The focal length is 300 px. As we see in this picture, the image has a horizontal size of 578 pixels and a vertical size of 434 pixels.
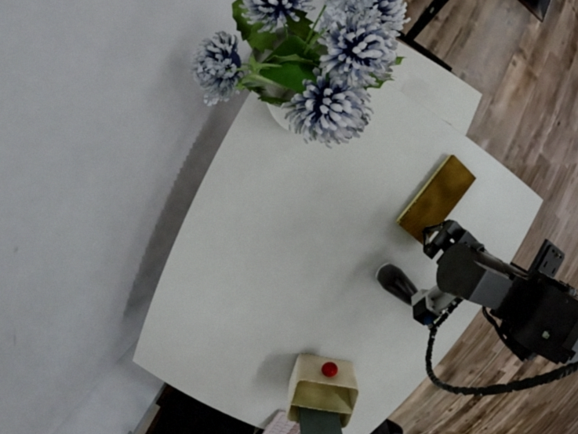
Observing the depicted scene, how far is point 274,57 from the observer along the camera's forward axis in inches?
7.83

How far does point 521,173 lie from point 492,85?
46.8 centimetres

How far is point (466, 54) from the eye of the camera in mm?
1070

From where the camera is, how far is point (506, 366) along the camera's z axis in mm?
1395

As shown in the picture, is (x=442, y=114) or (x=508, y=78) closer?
(x=442, y=114)

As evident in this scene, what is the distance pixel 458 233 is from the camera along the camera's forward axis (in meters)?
0.37

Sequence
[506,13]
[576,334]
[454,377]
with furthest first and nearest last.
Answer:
[454,377]
[506,13]
[576,334]

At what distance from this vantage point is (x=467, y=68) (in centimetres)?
108.5

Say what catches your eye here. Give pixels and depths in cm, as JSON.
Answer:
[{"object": "brown rectangular block", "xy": [452, 185], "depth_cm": 45.4}, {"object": "beige pen holder", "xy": [313, 384], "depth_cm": 53.9}, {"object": "toy aubergine", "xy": [395, 286], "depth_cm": 47.3}]

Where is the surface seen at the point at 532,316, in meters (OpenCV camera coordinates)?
(0.233, 0.106, 0.213)

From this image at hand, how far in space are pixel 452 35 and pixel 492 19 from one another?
301mm

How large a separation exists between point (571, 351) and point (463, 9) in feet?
5.01

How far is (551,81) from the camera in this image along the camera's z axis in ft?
3.37

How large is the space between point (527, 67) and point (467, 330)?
1.46 metres

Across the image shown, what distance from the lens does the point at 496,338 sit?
135.5 cm

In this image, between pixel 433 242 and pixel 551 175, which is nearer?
pixel 433 242

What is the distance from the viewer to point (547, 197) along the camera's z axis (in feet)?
3.82

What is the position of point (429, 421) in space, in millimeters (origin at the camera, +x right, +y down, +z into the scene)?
(877, 1396, 1519)
